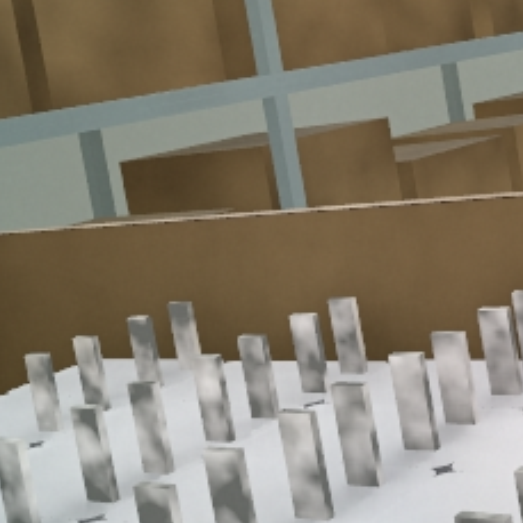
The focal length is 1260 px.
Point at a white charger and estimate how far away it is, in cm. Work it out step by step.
Location: (428, 425)
Edges: (390, 354), (464, 454)
Apparent span = √((464 - 390)² + (454 - 354)²) = 124 px
True span ≈ 2.0 cm
Depth = focal length · true span / apparent span = 1260 · 2.0 / 124 = 20.3 cm
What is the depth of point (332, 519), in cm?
18.1
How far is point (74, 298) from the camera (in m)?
0.341
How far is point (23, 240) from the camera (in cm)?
35.2
